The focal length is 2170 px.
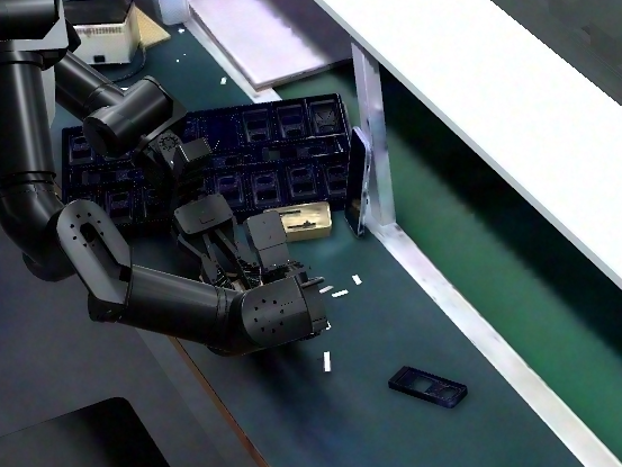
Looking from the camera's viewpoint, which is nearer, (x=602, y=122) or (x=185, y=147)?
(x=602, y=122)

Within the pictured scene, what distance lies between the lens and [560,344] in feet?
9.68

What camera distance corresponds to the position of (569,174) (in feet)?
8.67

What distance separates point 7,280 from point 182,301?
1.95m

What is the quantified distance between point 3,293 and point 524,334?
71.19 inches

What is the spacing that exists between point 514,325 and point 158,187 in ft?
1.89

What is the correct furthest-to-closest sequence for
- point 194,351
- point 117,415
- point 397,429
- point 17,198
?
point 117,415 > point 194,351 > point 397,429 > point 17,198

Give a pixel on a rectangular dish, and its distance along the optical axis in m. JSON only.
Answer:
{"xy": [321, 218], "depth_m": 3.252}

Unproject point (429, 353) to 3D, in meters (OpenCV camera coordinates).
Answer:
(0.161, 0.164, 2.960)

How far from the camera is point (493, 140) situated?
2.73 metres

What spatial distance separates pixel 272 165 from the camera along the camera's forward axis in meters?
3.40

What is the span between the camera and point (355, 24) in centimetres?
303.8

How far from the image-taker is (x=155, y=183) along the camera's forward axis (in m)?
3.19

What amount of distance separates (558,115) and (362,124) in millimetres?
474

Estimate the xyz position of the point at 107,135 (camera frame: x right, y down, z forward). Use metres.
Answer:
(-0.295, -0.142, 3.154)

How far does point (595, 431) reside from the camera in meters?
2.79

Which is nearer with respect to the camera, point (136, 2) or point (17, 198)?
point (17, 198)

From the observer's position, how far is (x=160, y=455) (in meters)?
3.54
